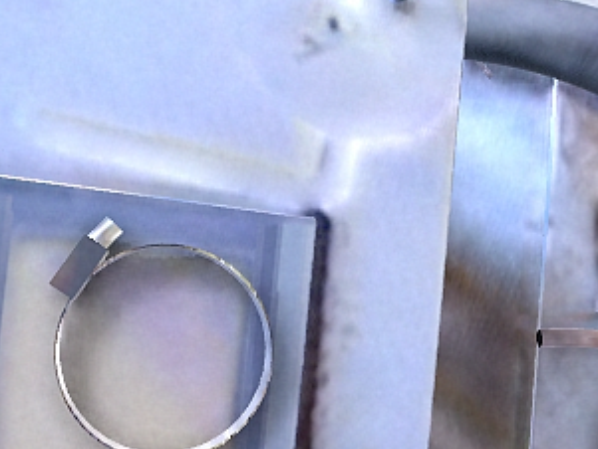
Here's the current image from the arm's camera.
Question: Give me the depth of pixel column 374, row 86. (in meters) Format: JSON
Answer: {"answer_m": 0.308}

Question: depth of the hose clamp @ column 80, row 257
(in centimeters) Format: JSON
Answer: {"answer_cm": 25.0}

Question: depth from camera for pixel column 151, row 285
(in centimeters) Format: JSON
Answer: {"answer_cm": 26.9}

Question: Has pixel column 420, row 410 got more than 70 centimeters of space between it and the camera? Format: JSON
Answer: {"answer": false}

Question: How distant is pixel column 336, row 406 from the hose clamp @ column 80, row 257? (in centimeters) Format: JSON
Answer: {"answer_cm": 11.8}

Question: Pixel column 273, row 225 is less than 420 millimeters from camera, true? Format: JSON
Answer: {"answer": true}

